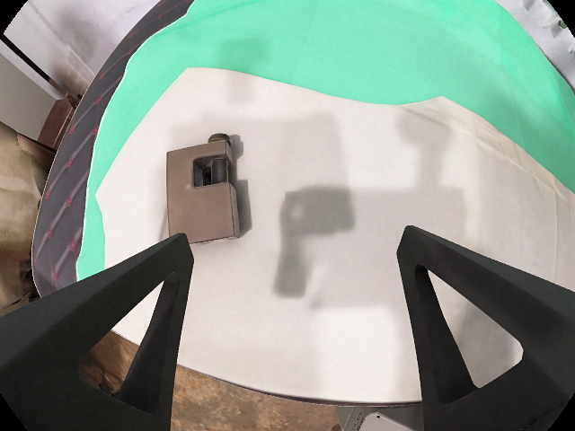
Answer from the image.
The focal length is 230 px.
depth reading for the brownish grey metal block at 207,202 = 142 mm
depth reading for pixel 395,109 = 176 mm
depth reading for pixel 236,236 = 146 mm
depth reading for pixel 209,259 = 154 mm
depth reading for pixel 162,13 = 214 mm
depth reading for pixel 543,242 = 155 mm
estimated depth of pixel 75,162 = 172 mm
